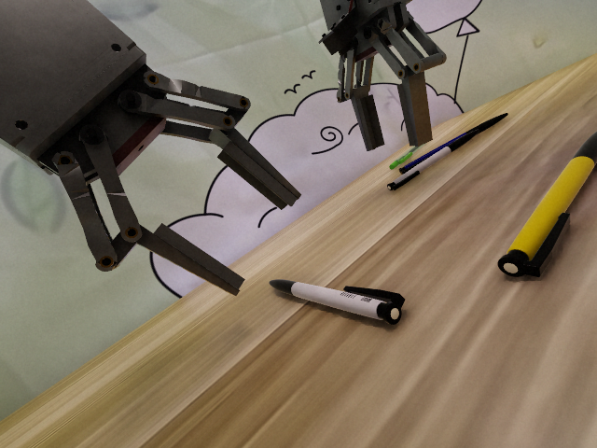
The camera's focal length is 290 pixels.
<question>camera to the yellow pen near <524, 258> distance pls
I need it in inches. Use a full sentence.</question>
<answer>Along the camera's viewing axis, the yellow pen near <524, 258> is 4.2 inches out.</answer>
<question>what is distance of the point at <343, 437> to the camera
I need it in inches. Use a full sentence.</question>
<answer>In camera coordinates, the point at <343, 437> has a depth of 3.4 inches.</answer>
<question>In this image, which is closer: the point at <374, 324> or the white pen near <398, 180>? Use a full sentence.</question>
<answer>Looking at the point at <374, 324> and the white pen near <398, 180>, the camera sits closer to the point at <374, 324>.</answer>
